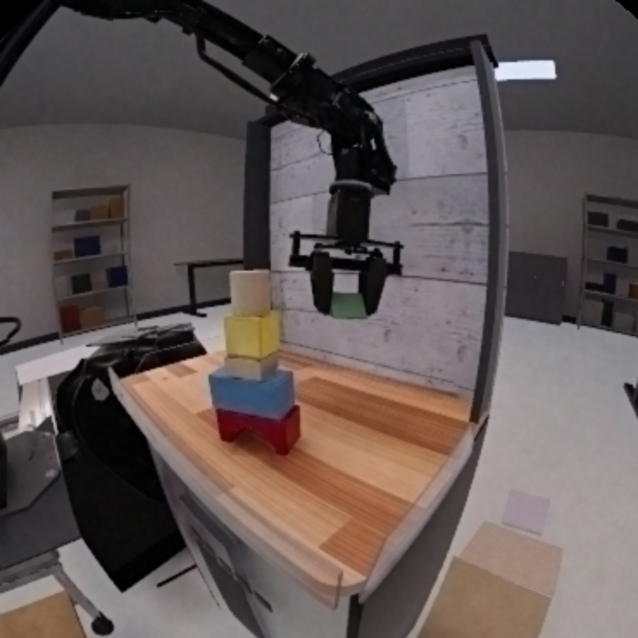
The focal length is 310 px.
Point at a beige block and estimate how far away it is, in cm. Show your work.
Position in the image: (233, 366)
Opposite edges: (226, 370), (279, 364)
Size in pixels = sqrt((279 - 226)**2 + (370 - 364)**2) = 53 px
Actual size ~ 3.9 cm
Depth = focal length * actual size / size in pixels = 310 * 3.9 / 53 = 22.8 cm
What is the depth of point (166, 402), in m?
0.299
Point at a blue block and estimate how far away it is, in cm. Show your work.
Position in the image: (233, 397)
Opposite edges: (210, 390), (294, 395)
Size in pixels = sqrt((294 - 210)**2 + (395 - 390)**2) = 84 px
Actual size ~ 6.4 cm
Depth = focal length * actual size / size in pixels = 310 * 6.4 / 84 = 23.6 cm
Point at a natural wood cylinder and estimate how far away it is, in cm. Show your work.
Position in the image: (249, 290)
Opposite edges: (250, 271), (250, 316)
Size in pixels = 316 - 271 = 45 px
Actual size ~ 3.0 cm
Depth = focal length * actual size / size in pixels = 310 * 3.0 / 45 = 20.7 cm
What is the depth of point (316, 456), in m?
0.221
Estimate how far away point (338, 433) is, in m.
0.251
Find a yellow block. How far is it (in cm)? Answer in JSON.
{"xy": [256, 330], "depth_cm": 20.2}
